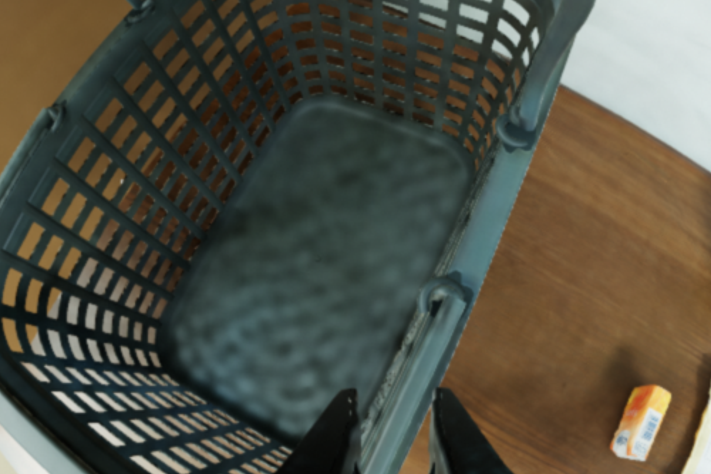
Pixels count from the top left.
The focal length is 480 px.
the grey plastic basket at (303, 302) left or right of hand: left
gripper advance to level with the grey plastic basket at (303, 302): 0.320 m
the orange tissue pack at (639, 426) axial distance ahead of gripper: 0.207 m
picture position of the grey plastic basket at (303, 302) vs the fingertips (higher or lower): higher
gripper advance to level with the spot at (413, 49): 0.377 m
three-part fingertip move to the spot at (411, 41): 0.014 m to the right, then 0.072 m up, then 0.372 m forward
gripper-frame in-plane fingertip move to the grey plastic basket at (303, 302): 0.092 m to the left, then 0.169 m down
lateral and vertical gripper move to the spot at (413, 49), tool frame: 0.015 m to the right, then 0.065 m up
